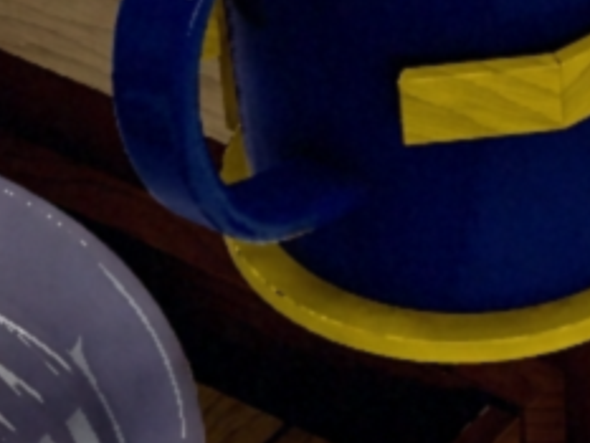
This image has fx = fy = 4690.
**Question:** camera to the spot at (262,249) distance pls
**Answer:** 669 mm

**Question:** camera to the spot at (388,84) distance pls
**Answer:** 627 mm

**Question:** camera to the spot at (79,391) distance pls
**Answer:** 802 mm

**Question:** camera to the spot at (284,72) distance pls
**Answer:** 637 mm

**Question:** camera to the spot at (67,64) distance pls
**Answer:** 820 mm

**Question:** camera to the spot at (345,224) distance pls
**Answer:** 649 mm

